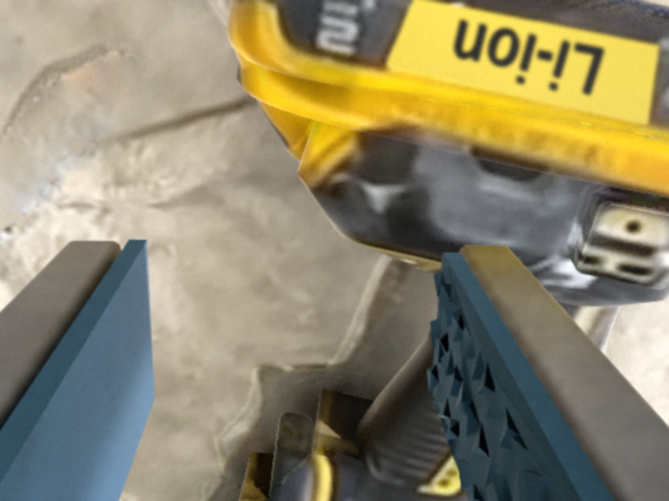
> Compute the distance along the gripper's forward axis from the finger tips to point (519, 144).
5.2 centimetres
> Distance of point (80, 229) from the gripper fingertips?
13.9 centimetres
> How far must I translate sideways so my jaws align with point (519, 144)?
4.0 centimetres to the right
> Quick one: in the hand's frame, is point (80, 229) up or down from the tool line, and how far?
2.4 centimetres down
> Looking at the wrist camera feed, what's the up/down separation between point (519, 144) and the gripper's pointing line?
1.1 centimetres up
